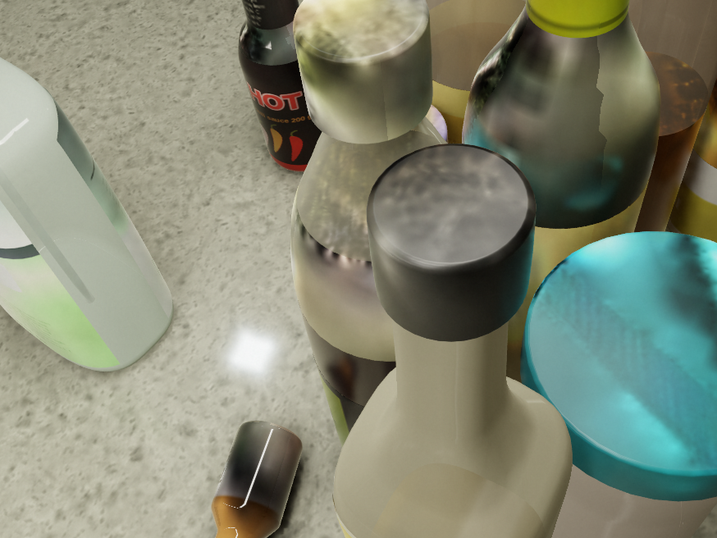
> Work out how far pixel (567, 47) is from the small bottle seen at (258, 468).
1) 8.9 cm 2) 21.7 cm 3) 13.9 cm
2
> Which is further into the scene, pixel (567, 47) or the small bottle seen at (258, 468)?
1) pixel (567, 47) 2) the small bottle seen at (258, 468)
2
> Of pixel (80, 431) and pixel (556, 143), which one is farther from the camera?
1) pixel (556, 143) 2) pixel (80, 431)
2
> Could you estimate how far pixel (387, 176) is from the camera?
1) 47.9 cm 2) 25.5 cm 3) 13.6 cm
3
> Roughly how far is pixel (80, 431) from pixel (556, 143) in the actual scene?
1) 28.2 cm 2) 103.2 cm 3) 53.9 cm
1
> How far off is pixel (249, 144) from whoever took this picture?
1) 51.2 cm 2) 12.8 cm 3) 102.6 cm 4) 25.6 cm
1
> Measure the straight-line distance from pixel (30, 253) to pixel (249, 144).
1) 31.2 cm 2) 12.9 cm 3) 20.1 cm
3
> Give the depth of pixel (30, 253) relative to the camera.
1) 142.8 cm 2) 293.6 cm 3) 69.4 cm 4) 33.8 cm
4
